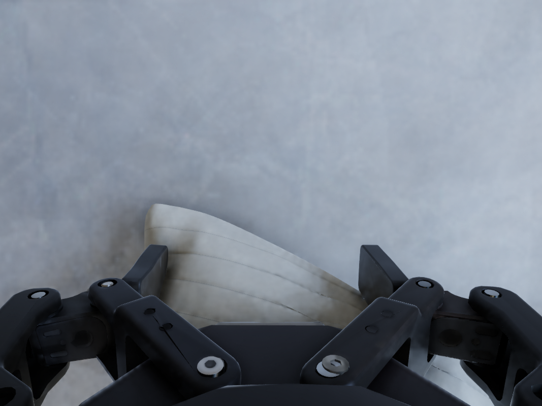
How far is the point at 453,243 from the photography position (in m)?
0.236

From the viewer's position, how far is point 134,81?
192mm

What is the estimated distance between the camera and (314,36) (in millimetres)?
195

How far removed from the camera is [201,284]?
0.482ft

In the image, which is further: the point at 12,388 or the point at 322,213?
the point at 322,213

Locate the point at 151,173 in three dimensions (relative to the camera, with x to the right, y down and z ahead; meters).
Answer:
(-0.066, -0.016, 0.204)

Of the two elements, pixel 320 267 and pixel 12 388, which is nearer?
pixel 12 388

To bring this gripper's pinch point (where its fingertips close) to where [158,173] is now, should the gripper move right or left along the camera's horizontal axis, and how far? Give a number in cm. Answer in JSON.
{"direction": "left", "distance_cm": 5.8}

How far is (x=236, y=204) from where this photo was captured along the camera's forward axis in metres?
0.212

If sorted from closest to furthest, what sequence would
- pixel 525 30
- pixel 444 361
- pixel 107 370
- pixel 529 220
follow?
pixel 107 370 → pixel 444 361 → pixel 525 30 → pixel 529 220

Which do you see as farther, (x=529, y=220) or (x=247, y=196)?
(x=529, y=220)

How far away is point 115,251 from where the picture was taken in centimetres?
21.2

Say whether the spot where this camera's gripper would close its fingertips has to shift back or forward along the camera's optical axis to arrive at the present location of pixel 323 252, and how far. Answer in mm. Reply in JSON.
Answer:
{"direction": "forward", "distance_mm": 46}

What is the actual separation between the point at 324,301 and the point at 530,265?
7.17 inches

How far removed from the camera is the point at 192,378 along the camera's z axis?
0.073 m

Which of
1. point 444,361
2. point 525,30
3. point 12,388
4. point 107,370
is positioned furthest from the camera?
point 525,30

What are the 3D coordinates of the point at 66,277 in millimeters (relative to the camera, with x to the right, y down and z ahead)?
(-119, 44, 214)

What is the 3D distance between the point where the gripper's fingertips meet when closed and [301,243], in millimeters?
48

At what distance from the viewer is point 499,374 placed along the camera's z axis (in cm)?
11.6

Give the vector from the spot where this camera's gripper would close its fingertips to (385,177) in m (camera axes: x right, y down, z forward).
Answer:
(0.069, -0.039, 0.040)

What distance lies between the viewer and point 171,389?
0.078m

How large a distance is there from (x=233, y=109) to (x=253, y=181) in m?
0.040

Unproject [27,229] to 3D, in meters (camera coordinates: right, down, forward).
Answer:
(-0.138, 0.015, 0.208)

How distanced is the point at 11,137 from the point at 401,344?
0.212 m

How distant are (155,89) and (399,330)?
0.537ft

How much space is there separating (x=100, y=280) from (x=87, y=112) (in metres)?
0.113
